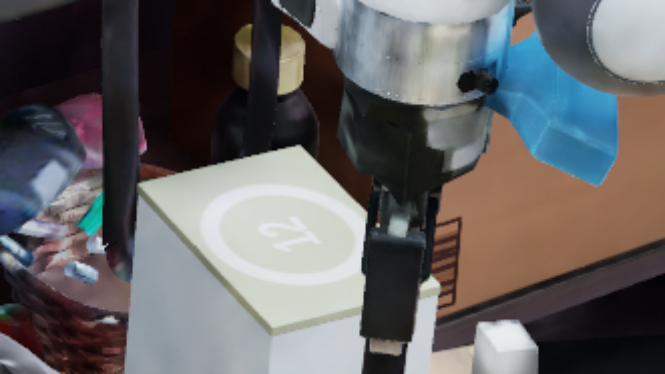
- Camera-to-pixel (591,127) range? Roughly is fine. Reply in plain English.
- About 2.3 m.
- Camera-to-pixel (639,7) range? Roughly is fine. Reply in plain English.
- About 2.2 m.
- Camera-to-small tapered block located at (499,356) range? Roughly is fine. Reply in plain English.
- About 2.8 m.
